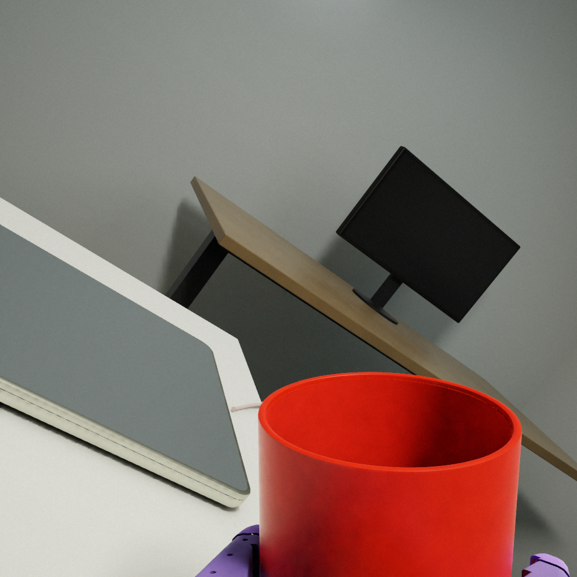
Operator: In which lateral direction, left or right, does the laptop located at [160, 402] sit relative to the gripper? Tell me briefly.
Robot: The laptop located at [160, 402] lies to the gripper's left.
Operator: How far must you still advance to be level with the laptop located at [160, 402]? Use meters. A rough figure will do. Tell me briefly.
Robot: The gripper's remaining advance to be level with the laptop located at [160, 402] is 0.20 m.
